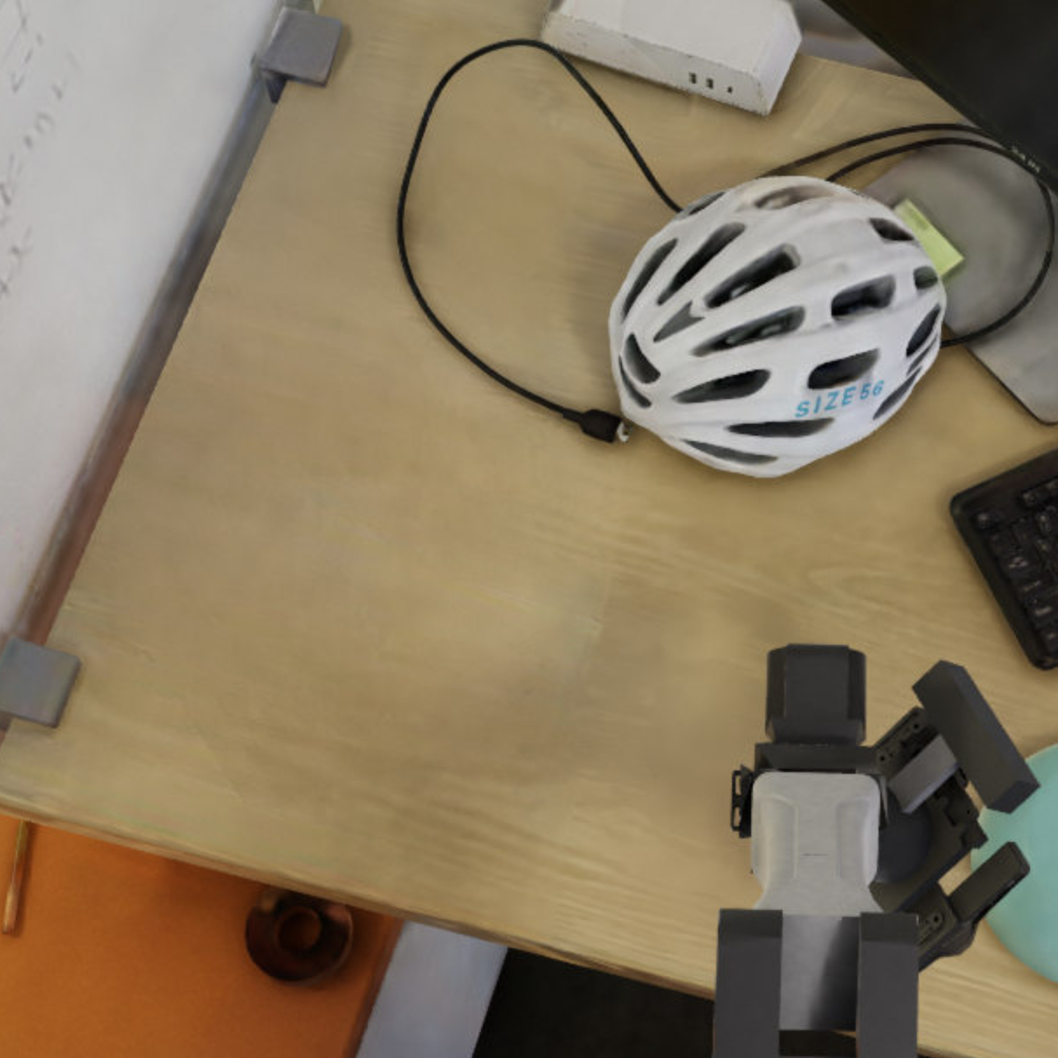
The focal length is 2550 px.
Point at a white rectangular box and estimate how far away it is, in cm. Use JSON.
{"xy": [738, 44], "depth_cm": 193.9}
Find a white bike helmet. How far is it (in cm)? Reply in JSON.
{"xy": [844, 300], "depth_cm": 179.5}
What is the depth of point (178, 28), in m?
1.835
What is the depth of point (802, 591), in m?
1.791
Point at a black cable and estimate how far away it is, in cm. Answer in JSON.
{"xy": [603, 429], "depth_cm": 183.4}
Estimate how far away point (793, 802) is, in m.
1.284
